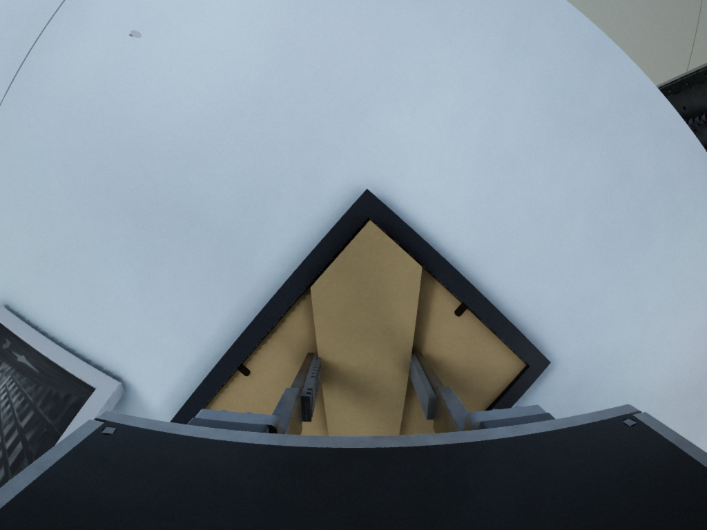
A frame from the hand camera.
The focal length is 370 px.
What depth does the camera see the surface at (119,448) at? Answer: Approx. 6.8 centimetres.
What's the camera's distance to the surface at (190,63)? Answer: Approx. 19.4 centimetres.
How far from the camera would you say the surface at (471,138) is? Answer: Approx. 19.8 centimetres.
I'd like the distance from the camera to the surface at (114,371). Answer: Approx. 21.0 centimetres.
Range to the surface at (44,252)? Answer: Approx. 20.3 centimetres.
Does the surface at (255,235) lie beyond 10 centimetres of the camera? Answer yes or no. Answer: Yes.
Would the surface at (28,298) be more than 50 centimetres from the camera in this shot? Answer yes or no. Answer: No.
